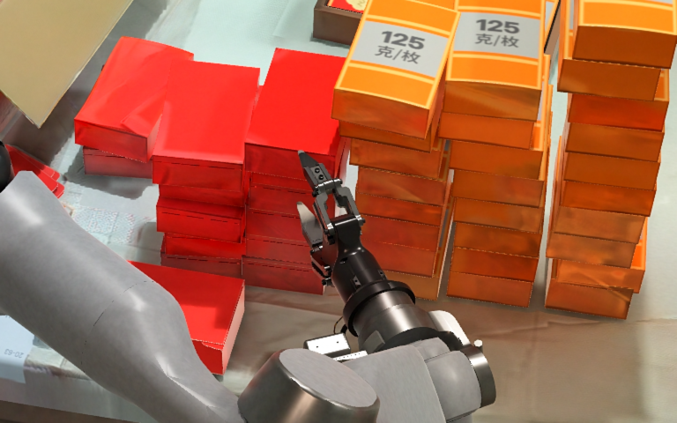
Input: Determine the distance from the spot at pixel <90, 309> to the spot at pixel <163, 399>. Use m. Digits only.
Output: 0.09
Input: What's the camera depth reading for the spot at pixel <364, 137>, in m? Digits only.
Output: 1.70
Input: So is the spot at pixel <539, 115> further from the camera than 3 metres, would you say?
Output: Nope.
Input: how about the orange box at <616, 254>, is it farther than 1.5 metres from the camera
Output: Yep.
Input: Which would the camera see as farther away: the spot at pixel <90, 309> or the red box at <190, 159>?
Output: red box at <190, 159>
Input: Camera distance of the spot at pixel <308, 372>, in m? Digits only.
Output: 1.15
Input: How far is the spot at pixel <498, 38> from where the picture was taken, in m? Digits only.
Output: 1.68
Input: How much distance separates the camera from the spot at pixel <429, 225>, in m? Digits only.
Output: 1.81
